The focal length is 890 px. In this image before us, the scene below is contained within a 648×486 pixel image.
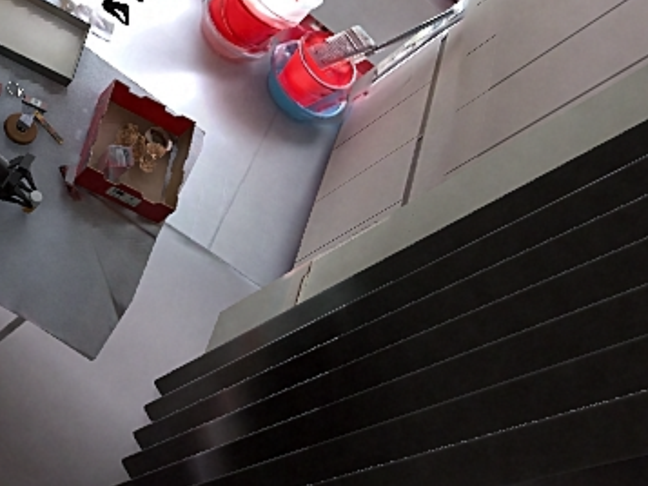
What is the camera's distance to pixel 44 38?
7.483ft

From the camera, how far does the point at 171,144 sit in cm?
240.2

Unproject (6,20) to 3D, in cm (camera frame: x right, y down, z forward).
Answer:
(-83.9, -58.4, 222.2)

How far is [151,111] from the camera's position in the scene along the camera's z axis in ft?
7.77

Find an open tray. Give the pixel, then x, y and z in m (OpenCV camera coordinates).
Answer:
[24, 22], at (-0.801, -0.587, 2.258)

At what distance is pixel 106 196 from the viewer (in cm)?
221.7

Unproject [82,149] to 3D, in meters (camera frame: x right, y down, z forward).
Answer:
(-0.622, -0.237, 2.228)

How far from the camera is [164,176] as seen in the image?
236.8cm

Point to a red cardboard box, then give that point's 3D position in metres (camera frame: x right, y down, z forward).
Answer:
(106, 120), at (-0.582, -0.324, 2.311)

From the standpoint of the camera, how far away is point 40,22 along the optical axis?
7.523ft

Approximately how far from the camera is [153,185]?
2332mm

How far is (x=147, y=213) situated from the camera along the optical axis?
7.423ft
